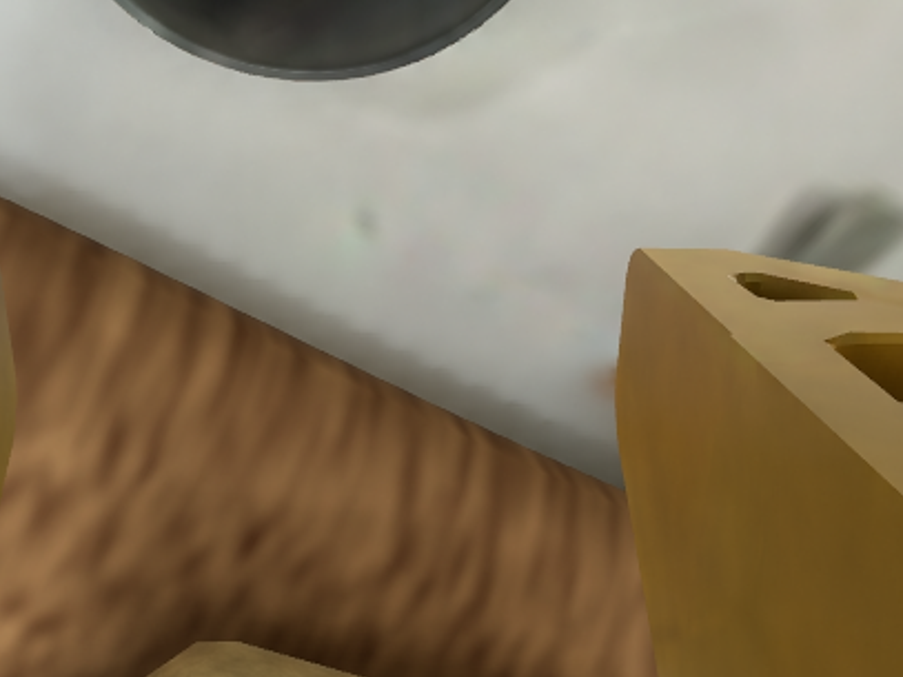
Question: To get my fingers lined up with the spot at pixel x=353, y=5, which way and how far do I move sideways (centimeters)?
Answer: 0.2 centimetres to the right.

Question: Camera view: the spot at pixel x=254, y=274 left or right of the gripper?
Answer: Left.

Question: Moving forward 30 centimetres along where it's aimed, does the hand stay short of the spot at pixel x=254, y=274?
Answer: No.

Question: How far ahead of the fingertips, along the gripper's axis, is the spot at pixel x=353, y=5 (centimeters)?
Answer: 9.3 centimetres.

